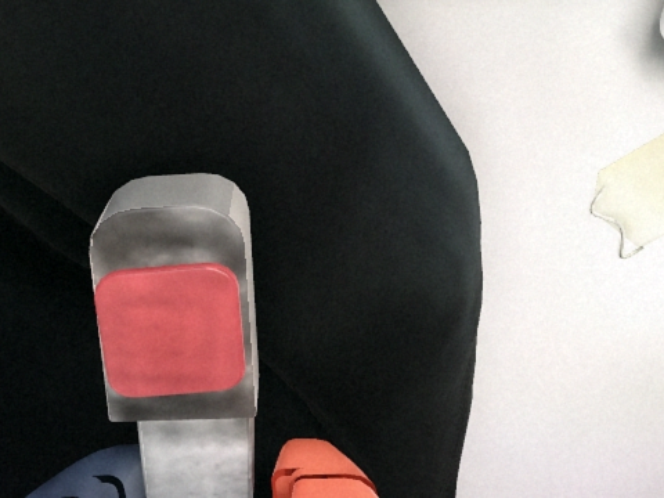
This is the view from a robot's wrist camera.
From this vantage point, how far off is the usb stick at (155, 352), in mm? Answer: 61 mm
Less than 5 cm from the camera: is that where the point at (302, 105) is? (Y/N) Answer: N
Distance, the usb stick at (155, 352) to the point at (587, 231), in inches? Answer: 4.8 in
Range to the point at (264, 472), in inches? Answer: 6.6 in
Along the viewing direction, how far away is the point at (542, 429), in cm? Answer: 19.9 cm
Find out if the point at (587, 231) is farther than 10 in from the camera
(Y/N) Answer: N
